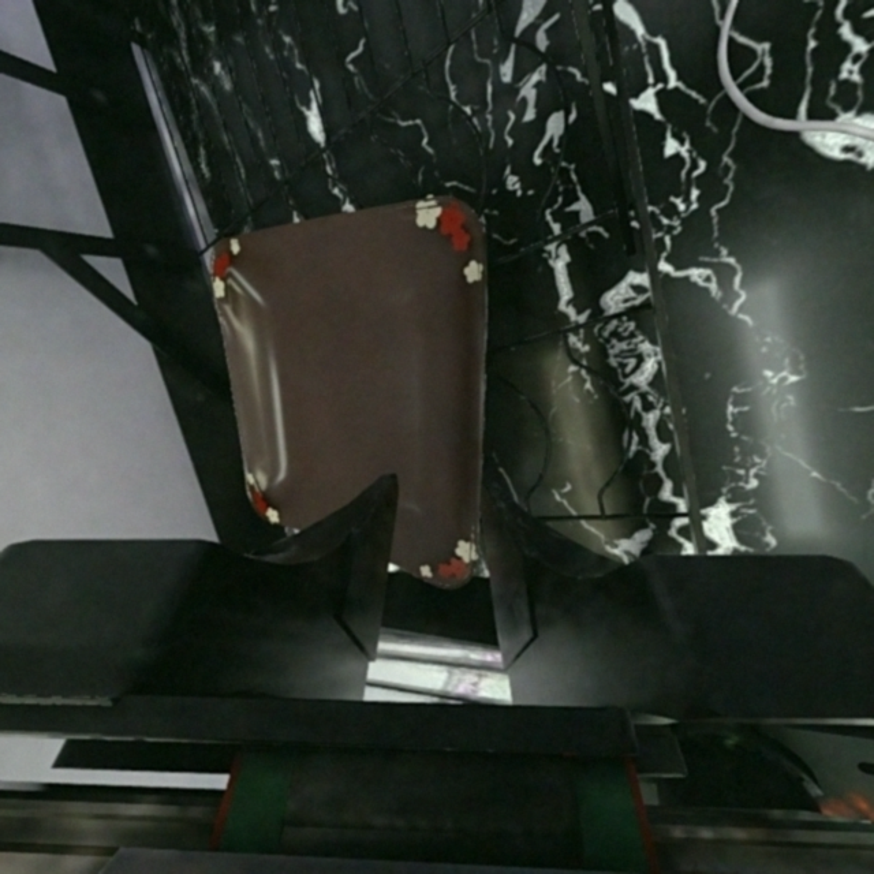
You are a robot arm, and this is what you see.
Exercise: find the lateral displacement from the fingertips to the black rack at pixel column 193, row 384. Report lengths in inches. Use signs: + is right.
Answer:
-6.9
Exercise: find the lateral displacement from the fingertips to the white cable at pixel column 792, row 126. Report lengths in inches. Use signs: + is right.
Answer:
+4.2
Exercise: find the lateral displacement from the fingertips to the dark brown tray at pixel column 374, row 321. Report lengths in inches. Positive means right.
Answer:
-1.4
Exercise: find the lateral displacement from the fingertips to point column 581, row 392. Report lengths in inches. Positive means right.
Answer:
+2.8
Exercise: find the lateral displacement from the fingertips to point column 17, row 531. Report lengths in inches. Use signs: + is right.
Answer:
-9.4
